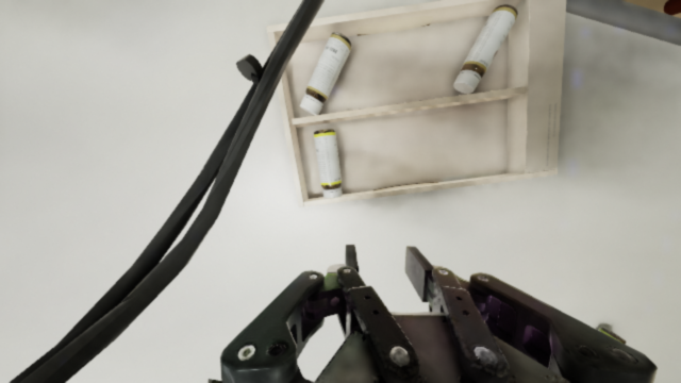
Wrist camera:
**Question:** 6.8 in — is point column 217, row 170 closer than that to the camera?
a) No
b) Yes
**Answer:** b) Yes

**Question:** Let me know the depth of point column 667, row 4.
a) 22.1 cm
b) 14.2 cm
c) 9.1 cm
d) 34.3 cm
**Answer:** d) 34.3 cm

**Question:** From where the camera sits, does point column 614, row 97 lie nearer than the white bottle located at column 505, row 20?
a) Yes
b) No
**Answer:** b) No

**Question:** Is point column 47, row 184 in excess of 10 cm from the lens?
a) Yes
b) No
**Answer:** a) Yes

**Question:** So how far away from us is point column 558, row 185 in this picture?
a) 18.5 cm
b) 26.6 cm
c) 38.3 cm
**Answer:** b) 26.6 cm

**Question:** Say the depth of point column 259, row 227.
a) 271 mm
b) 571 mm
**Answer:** a) 271 mm

